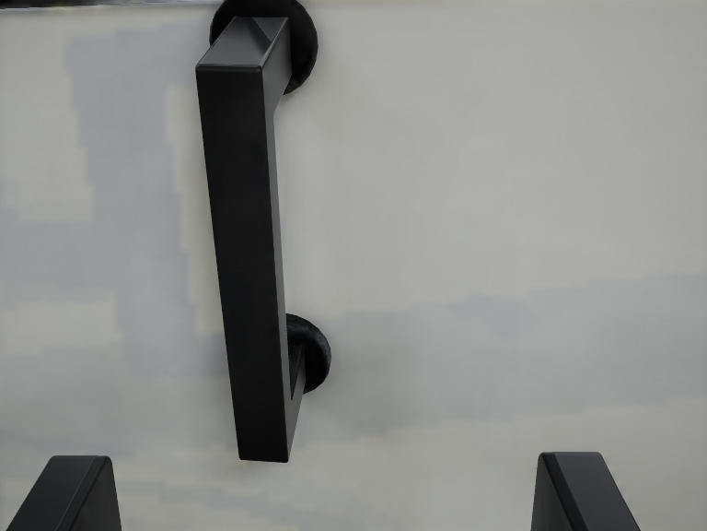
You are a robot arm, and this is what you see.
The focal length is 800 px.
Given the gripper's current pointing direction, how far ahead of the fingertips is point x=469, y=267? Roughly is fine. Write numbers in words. eight centimetres
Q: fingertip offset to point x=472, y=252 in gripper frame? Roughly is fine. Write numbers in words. right: three centimetres, up: one centimetre, forward: eight centimetres
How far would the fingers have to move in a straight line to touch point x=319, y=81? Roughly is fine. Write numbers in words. eight centimetres
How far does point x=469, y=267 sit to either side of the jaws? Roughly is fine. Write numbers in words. right: three centimetres
